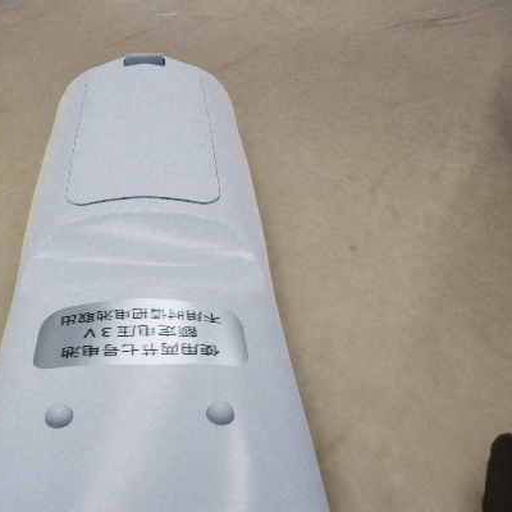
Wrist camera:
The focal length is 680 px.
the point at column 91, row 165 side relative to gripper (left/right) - left
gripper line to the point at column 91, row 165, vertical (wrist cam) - up: 2 cm
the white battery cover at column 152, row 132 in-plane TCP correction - left: 0 cm / up: 2 cm
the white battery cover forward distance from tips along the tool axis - 6 cm
